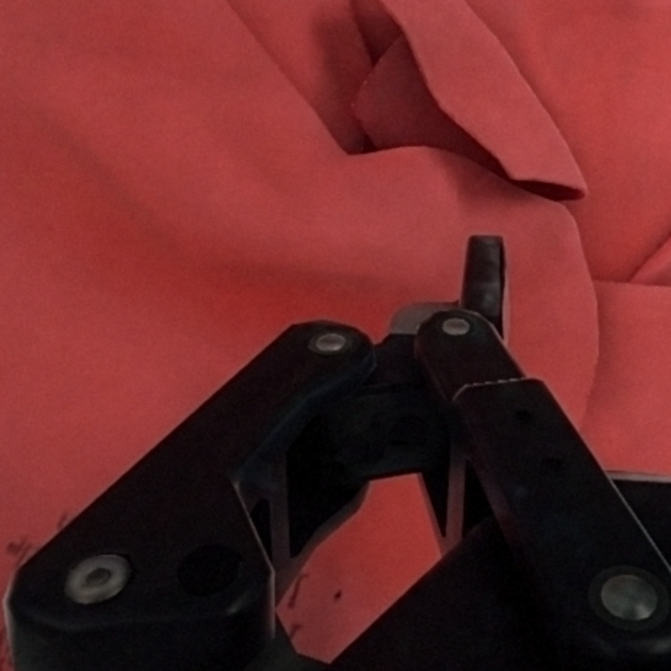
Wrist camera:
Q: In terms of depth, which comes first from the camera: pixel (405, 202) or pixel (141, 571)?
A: pixel (141, 571)
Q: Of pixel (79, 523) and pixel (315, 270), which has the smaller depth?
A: pixel (79, 523)
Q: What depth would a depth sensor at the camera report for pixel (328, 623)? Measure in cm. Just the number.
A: 24.4
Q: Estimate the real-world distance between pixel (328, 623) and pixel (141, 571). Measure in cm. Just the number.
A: 16.5
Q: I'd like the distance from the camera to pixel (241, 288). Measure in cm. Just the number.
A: 24.0
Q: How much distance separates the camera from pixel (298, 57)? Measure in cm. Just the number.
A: 25.7
